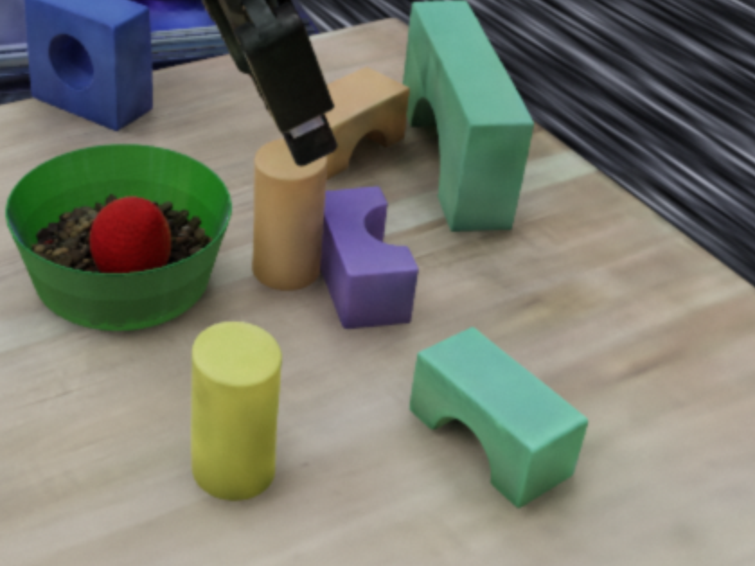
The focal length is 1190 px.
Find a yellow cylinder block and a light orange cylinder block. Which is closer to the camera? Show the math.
Yellow cylinder block: at (230, 442), depth ~ 51.2 cm
Light orange cylinder block: at (301, 203), depth ~ 62.0 cm
Comparison: 51.2 < 62.0
Closer: yellow cylinder block
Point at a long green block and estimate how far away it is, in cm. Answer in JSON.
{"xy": [437, 78], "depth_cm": 72.3}
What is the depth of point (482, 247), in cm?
69.5
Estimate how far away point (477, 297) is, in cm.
65.8
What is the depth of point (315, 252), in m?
0.65
